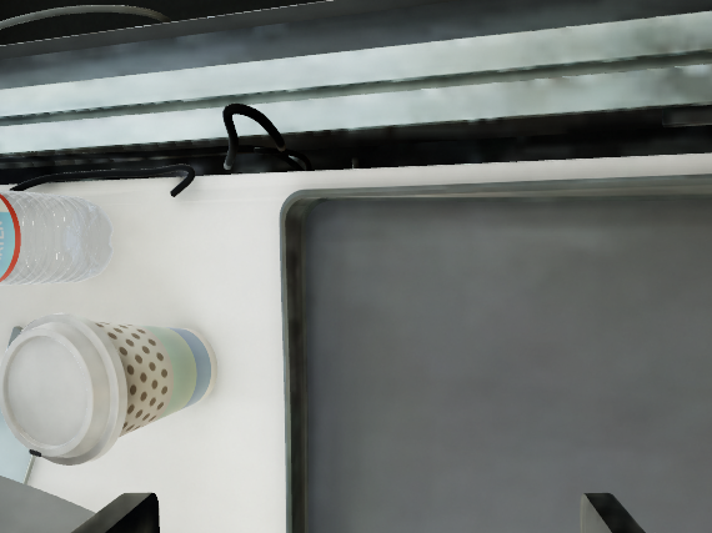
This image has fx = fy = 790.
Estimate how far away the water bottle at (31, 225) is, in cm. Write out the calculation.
Actual span ≈ 6.4 cm
Edges: (31, 192), (31, 284)
Span in the image = 284 − 192 = 92 px
Distance = focal length × actual span ÷ span in the image = 790 × 6.4 ÷ 92 = 55.0 cm
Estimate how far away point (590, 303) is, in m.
0.471
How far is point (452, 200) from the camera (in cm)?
49.9
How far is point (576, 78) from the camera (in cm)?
60.2
